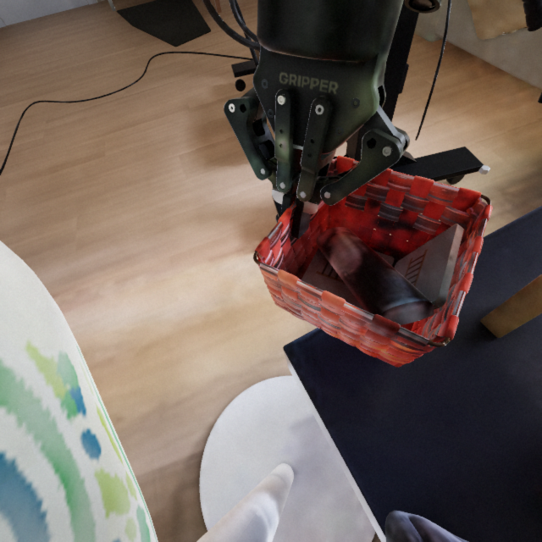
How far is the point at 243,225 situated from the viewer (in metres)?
0.988

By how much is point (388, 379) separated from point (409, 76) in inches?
63.77

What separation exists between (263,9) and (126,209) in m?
1.123

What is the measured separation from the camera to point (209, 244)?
3.152 feet

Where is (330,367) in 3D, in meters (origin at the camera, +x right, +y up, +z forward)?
(0.066, -0.106, 0.311)

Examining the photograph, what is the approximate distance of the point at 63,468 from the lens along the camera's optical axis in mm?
95

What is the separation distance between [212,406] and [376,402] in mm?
508

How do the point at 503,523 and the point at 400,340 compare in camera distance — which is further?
the point at 503,523

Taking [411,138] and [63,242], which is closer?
[63,242]

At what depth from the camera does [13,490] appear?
0.257 ft

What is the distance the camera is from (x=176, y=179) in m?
1.170

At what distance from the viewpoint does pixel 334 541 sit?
20.38 inches

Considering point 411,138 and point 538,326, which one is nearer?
point 538,326

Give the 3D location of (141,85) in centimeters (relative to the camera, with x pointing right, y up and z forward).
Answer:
(-76.9, 110.7, 168.4)

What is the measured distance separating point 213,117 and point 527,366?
150.0cm

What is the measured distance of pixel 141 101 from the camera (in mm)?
1574

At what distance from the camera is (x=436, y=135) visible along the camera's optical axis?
112.6 cm
